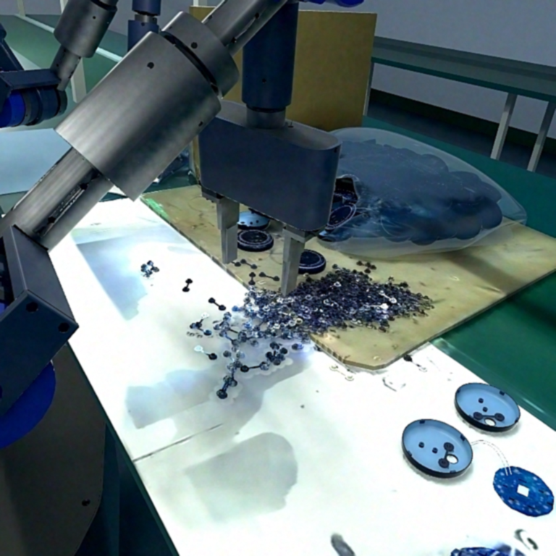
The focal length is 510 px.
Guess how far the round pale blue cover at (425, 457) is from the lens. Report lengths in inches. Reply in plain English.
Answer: Estimated at 19 inches.
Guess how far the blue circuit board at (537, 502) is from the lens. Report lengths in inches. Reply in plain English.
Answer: Estimated at 18 inches.
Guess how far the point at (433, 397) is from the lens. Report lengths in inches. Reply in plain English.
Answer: Estimated at 22 inches.
